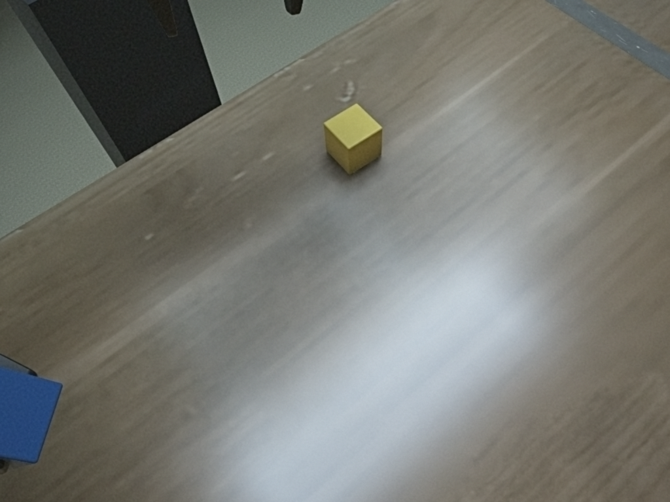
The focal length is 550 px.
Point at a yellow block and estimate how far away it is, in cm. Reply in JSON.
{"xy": [353, 146], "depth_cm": 33.9}
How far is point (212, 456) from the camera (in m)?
0.281
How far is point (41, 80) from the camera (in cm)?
148.0
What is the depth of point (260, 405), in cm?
29.2
